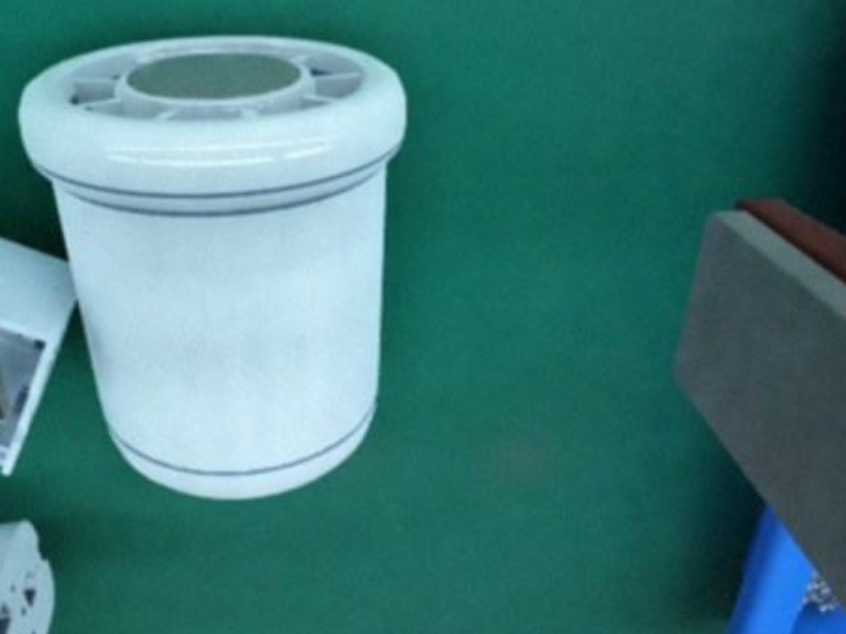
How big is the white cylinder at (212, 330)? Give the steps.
True size ~ 7.8 cm
Edge pixels: (212, 35), (212, 497)
Size in pixels = 497 - 35 = 462 px
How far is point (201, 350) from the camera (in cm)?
10.9
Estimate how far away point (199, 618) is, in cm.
21.3
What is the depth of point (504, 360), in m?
0.178
